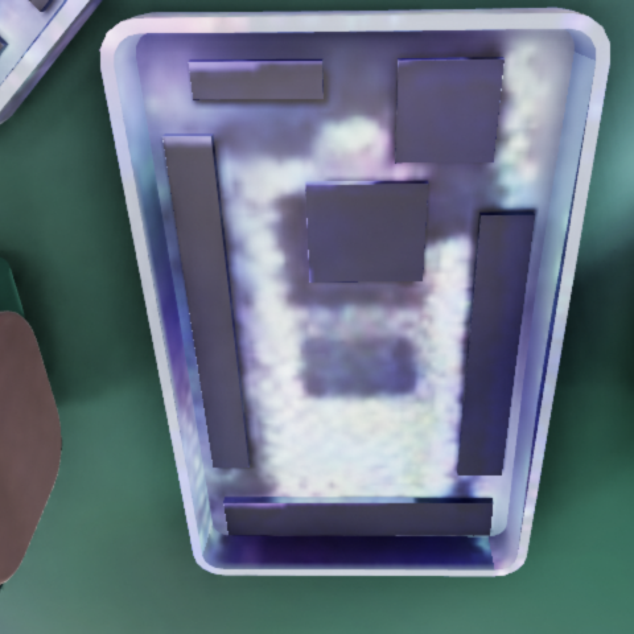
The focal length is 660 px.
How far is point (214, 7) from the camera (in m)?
0.089
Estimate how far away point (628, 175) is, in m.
0.100
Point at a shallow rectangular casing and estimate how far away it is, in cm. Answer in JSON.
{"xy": [415, 391], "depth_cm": 11.7}
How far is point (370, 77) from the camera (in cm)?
9.2
